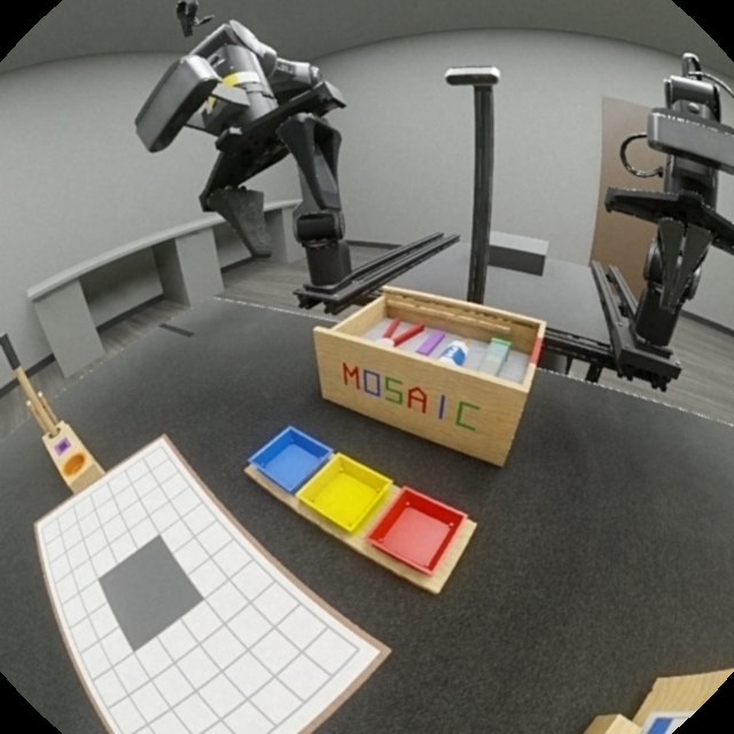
The stick at (26, 388) sits 22.5 cm from the camera.
The point at (467, 510) sits 26.0 cm from the camera.
From the viewpoint of this photo, the rack at (75, 476) is 21.9 cm away.
The yellow dish at (334, 494) and the point at (650, 251) differ in depth, and the closer of them is the yellow dish at (334, 494).
